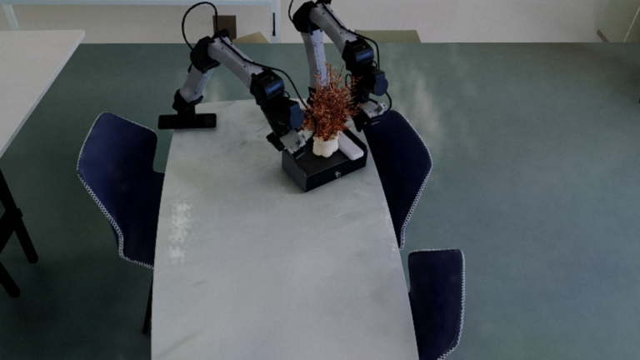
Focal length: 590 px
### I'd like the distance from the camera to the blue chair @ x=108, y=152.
6.4 feet

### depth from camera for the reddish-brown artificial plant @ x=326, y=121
5.6 feet

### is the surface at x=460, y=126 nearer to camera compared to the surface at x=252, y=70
No

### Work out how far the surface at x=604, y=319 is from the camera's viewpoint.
7.9 feet

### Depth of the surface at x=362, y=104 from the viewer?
6.0 feet

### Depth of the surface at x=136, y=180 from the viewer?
7.0 feet

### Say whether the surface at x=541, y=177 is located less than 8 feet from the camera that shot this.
No

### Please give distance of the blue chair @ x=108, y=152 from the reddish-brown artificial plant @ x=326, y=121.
2.5 feet

